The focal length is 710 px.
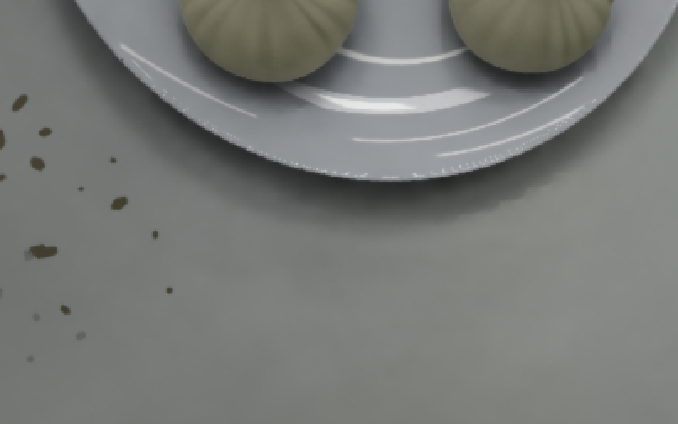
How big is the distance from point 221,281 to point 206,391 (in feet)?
0.17

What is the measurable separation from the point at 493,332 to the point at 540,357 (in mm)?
29

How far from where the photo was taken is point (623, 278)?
35.6 centimetres

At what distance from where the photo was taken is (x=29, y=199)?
0.35 meters

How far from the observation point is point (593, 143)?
0.35 metres

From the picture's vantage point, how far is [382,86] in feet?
1.10

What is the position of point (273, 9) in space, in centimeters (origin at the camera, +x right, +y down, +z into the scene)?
(-2.6, -8.2, 28.8)

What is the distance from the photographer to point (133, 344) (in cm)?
35.3

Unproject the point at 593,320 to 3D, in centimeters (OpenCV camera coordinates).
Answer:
(13.2, 5.7, 35.7)

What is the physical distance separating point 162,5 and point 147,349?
0.16 meters

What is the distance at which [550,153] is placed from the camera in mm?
349

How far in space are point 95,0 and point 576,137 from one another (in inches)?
9.15

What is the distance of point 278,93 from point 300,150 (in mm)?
31

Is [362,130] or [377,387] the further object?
[377,387]

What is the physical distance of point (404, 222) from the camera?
35.1 cm

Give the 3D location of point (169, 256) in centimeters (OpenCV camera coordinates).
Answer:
(-7.9, 2.1, 35.0)

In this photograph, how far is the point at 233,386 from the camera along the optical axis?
0.36 meters

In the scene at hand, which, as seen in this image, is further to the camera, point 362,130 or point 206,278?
point 206,278

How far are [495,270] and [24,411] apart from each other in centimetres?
23.1

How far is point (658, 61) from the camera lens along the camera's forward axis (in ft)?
1.14
